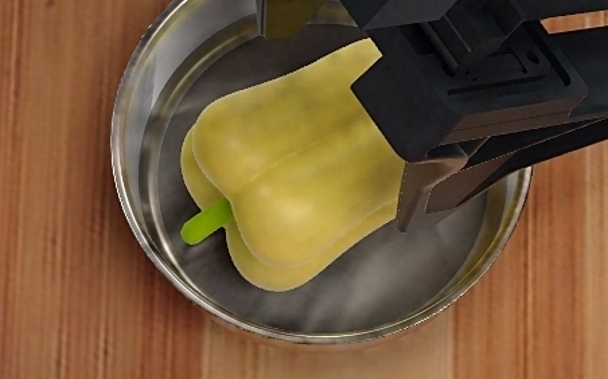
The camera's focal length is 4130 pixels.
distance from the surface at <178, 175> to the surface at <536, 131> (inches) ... 5
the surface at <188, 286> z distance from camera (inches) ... 38
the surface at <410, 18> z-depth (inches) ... 31
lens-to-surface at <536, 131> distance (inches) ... 35
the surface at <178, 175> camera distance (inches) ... 39
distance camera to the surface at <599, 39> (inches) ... 35
